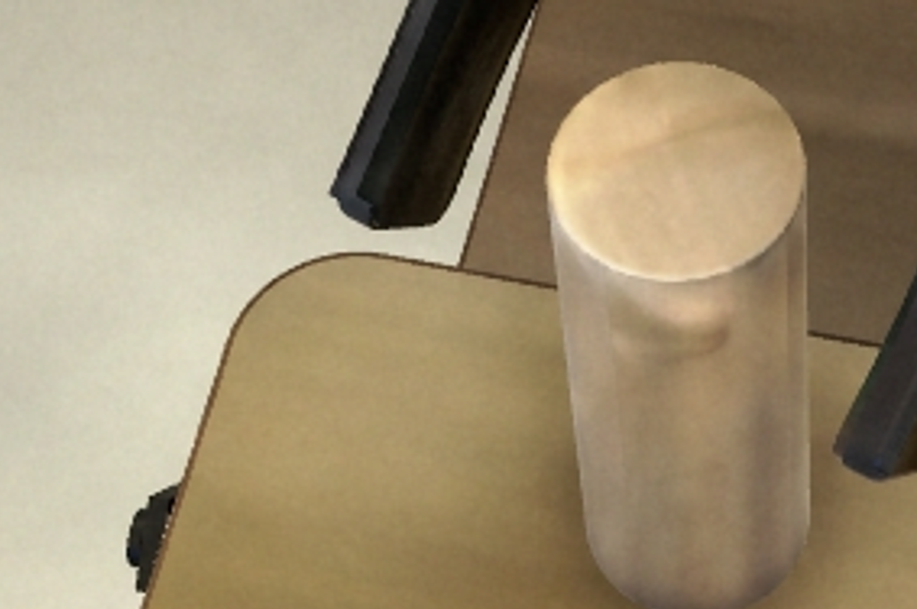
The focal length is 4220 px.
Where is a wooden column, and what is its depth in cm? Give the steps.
Pixel: (678, 276)
Edge pixels: (564, 341), (806, 338)
Span in pixels = sqrt((806 - 564)^2 + (341 - 338)^2) = 242 px
Actual span ≈ 2.9 cm
Distance = focal length * actual span / span in pixels = 4220 * 2.9 / 242 = 50.6 cm
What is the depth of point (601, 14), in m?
0.751
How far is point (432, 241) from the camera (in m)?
1.553
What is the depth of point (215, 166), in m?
1.580
